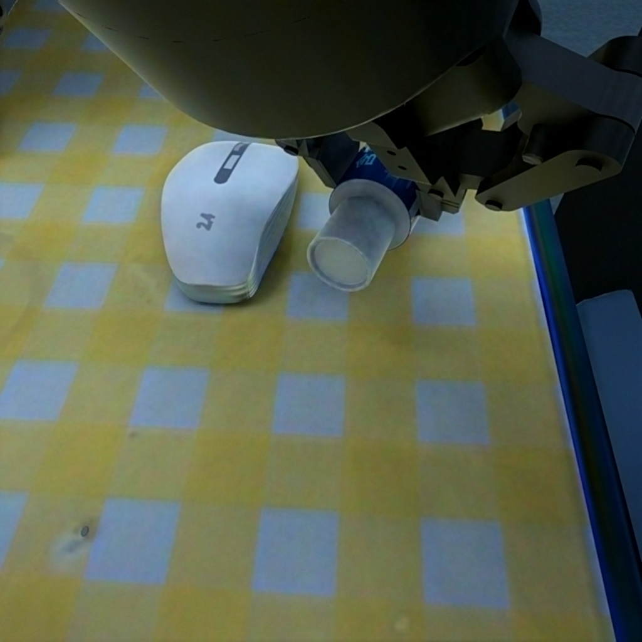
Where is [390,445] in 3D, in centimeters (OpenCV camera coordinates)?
(2.6, 4.7, 20.3)

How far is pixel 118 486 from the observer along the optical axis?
0.196 metres

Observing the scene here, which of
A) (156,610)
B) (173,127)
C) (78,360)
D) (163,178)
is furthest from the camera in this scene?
(173,127)

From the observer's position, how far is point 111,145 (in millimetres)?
311

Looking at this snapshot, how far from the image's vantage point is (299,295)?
0.245 metres

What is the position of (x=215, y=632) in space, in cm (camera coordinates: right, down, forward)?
(-3.3, 9.7, 16.8)

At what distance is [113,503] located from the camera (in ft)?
0.630

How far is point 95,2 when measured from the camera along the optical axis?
60 mm

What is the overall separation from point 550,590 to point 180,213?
19.9 cm

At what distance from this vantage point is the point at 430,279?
0.249 meters

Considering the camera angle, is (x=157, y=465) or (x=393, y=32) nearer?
(x=393, y=32)

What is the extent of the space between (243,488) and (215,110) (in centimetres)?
14.5

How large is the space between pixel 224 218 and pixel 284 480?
0.111m

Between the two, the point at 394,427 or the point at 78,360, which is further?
the point at 78,360

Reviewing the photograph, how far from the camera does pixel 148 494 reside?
194 millimetres

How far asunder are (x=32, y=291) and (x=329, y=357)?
0.464ft

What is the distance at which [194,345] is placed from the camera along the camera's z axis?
231 millimetres
